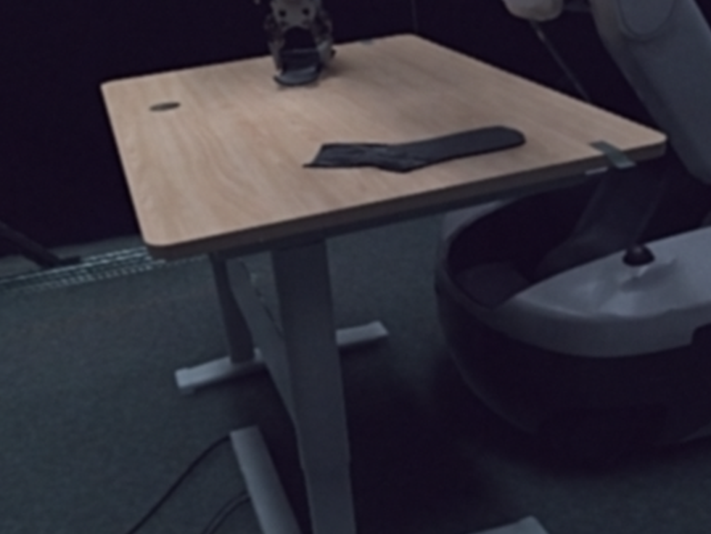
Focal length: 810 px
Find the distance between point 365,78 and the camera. 1.32m.
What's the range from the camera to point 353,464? 1.43m.
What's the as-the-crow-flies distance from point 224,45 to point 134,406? 1.22m.
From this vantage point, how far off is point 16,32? 2.27m.
